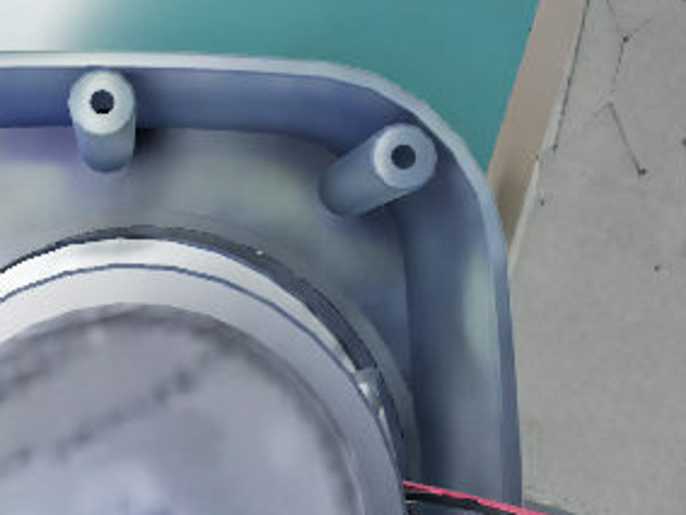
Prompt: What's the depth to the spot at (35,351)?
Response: 9.1 centimeters

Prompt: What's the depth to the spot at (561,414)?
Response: 69.1 centimeters

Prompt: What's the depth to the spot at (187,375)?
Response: 9.4 centimeters

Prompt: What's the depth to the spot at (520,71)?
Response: 15.6 centimeters

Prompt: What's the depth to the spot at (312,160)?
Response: 12.5 centimeters

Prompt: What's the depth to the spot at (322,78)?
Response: 9.9 centimeters

